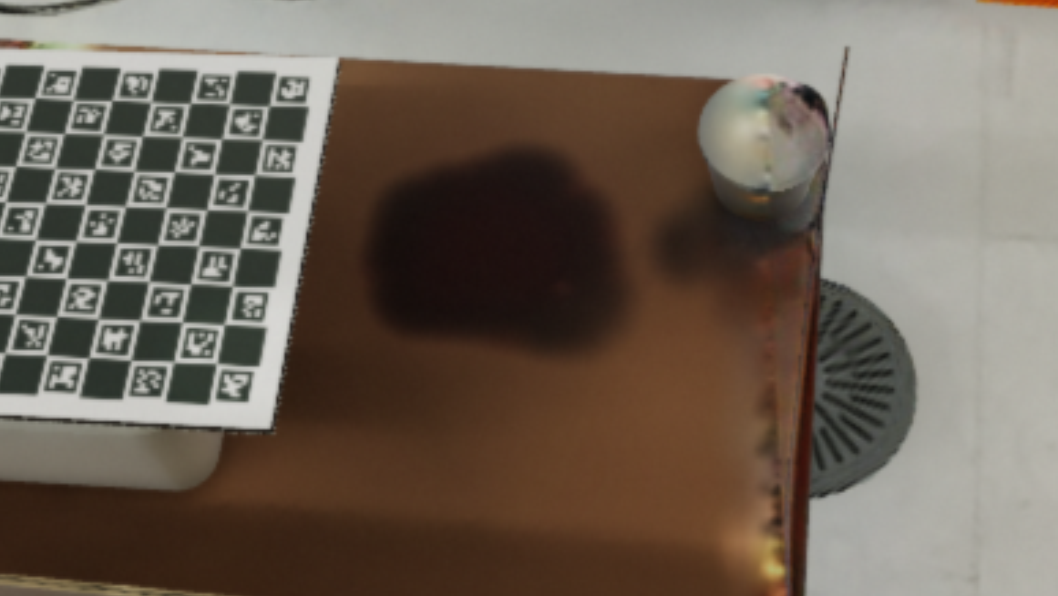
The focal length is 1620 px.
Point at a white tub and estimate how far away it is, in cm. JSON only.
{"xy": [148, 468], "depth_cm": 81.6}
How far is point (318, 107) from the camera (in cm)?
78.9
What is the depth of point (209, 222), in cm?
76.4
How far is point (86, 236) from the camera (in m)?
0.766
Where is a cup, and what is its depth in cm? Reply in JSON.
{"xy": [769, 157], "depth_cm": 85.0}
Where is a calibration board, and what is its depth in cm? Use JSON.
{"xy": [157, 214], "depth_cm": 76.9}
